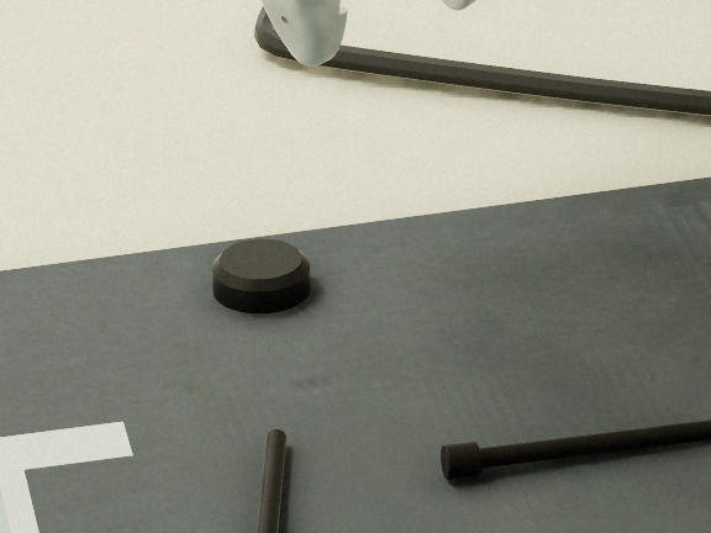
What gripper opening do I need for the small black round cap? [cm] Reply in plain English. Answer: The small black round cap measures 1.5 cm across.
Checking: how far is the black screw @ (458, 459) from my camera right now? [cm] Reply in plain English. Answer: From the viewpoint of this photo, the black screw @ (458, 459) is 51.3 cm away.
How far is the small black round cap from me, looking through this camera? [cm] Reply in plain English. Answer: The distance from the camera to the small black round cap is 55.8 cm.
